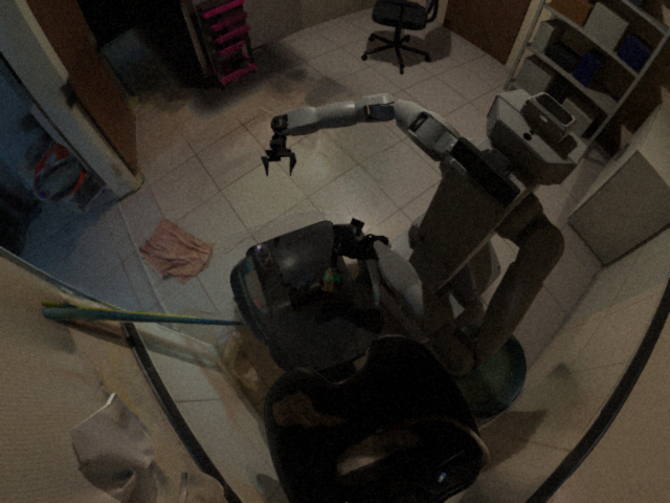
Q: From this vantage point, how far off is the dark magenta rack at (218, 25)? Round it.
A: Somewhere near 195 cm.
Q: Which of the greyish cloth at (128, 444) or the pinkish-brown rag at (183, 264) is the shorter distance from the camera?
A: The greyish cloth is the nearer one.
Q: Please determine whether point (298, 119) is closer to the camera than point (111, 402).
A: no
Q: What is the depth value of point (517, 118)? Round it.
A: 70 cm, roughly.
Q: The pinkish-brown rag at (183, 264) from the greyish cloth at (128, 444), distance? Round it.
A: About 162 cm apart.
Q: How far off is point (222, 8) from whoever took this picture? Round it.
A: The depth is 185 cm.
